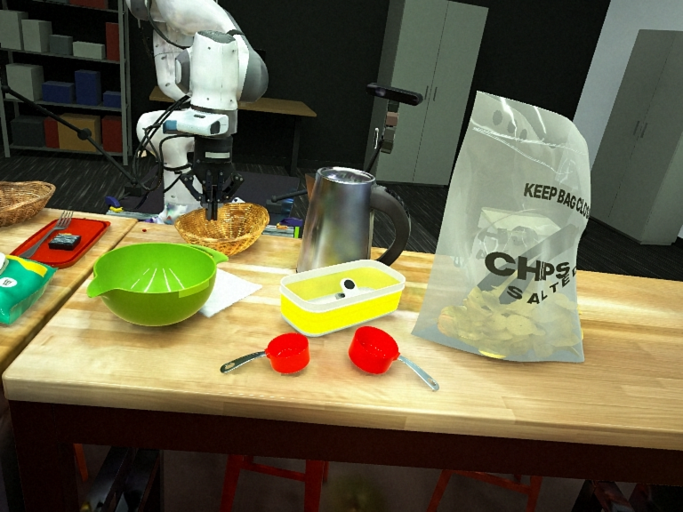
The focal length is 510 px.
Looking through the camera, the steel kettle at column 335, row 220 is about 97.2 cm away.
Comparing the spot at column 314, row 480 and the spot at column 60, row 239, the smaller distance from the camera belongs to the spot at column 60, row 239.
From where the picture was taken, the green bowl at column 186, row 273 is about 91.3 cm away.
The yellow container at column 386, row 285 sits 100.2 cm from the camera.
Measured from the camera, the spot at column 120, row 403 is 69.5 cm away.
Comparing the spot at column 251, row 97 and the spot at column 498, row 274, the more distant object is the spot at column 251, row 97.
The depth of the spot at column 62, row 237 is 100.7 cm.
